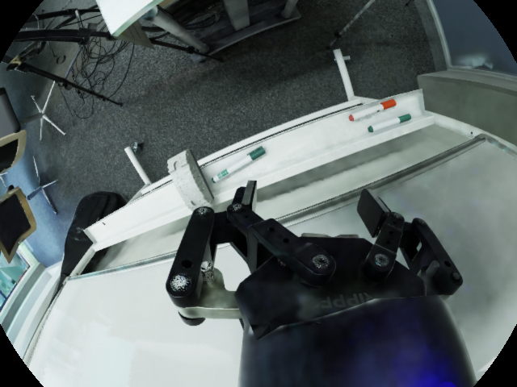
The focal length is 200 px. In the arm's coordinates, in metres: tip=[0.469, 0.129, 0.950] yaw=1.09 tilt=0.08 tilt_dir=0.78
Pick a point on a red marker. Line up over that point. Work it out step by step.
Red marker: pixel (354, 117)
Spot straight below the gripper: (264, 105)
Gap right in the image ≈ 0.173 m
Gap up in the image ≈ 0.040 m (measured parallel to the ground, though from here the point appears below the landing spot)
Image right, in the arm's axes = (cos(yaw), sin(yaw)) = (cos(1.09), sin(1.09)) = (0.462, 0.887)
Image up, in the arm's axes = (-sin(yaw), cos(yaw)) = (-0.887, 0.462)
Move = gap right · image right + gap up · image up = 0.173 · (0.462, 0.887) + 0.040 · (-0.887, 0.462) = (0.044, 0.172) m
New position = tip + move = (0.469, 0.129) + (0.044, 0.172) = (0.513, 0.301) m
Length of the move = √(0.044² + 0.172²) = 0.178 m
Lined up to begin with (within 0.02 m)? 0.178 ≥ 0.02, so no
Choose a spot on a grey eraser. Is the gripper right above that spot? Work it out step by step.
Grey eraser: pixel (189, 166)
Spot straight below the gripper: (264, 105)
Gap right in the image ≈ -0.183 m
Gap up in the image ≈ -0.077 m
Image right, in the arm's axes = (cos(yaw), sin(yaw)) = (cos(1.09), sin(1.09)) = (0.462, 0.887)
Image up, in the arm's axes = (-sin(yaw), cos(yaw)) = (-0.887, 0.462)
Move = gap right · image right + gap up · image up = -0.183 · (0.462, 0.887) + (-0.077) · (-0.887, 0.462) = (-0.016, -0.198) m
New position = tip + move = (0.469, 0.129) + (-0.016, -0.198) = (0.453, -0.069) m
Length of the move = √((-0.016)² + (-0.198)²) = 0.199 m
Lined up (within 0.02 m)? 0.199 ≥ 0.02, so no
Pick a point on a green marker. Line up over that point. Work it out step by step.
Green marker: pixel (215, 178)
Spot straight below the gripper: (264, 105)
Gap right in the image ≈ -0.137 m
Gap up in the image ≈ -0.124 m
Image right, in the arm's axes = (cos(yaw), sin(yaw)) = (cos(1.09), sin(1.09)) = (0.462, 0.887)
Image up, in the arm's axes = (-sin(yaw), cos(yaw)) = (-0.887, 0.462)
Move = gap right · image right + gap up · image up = -0.137 · (0.462, 0.887) + (-0.124) · (-0.887, 0.462) = (0.047, -0.179) m
New position = tip + move = (0.469, 0.129) + (0.047, -0.179) = (0.516, -0.050) m
Length of the move = √(0.047² + (-0.179)²) = 0.185 m
Lined up to begin with (within 0.02 m)? 0.185 ≥ 0.02, so no
